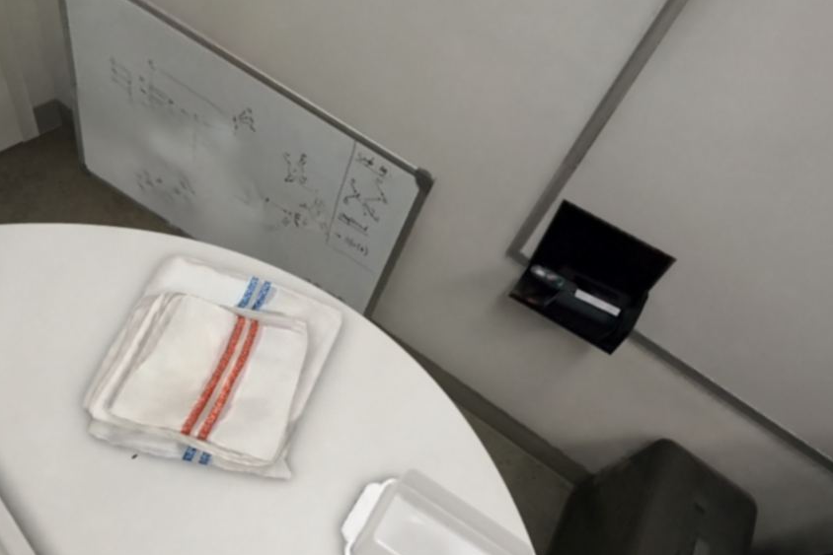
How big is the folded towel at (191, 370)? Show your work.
Physical size: about 17.3 cm
Opposite edges: (117, 351), (293, 397)
Size in the image = sqrt((293 - 117)^2 + (397 - 351)^2) = 182 px
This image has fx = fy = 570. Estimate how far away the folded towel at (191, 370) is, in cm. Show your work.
Depth = focal length * physical size / size in the image = 570 * 17.3 / 182 = 54.2 cm
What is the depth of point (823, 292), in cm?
83.8
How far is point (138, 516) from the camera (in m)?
0.50
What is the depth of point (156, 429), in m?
0.51
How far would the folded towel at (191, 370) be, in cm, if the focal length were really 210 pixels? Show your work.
Depth = focal length * physical size / size in the image = 210 * 17.3 / 182 = 20.0 cm
